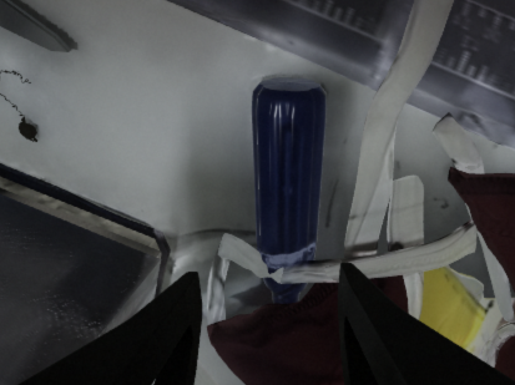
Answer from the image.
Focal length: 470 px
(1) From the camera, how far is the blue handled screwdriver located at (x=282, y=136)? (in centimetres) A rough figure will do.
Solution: About 14 centimetres.
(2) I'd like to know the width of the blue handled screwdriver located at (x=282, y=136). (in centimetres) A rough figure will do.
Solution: About 2 centimetres.
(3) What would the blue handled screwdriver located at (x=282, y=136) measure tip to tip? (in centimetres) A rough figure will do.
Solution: About 6 centimetres.
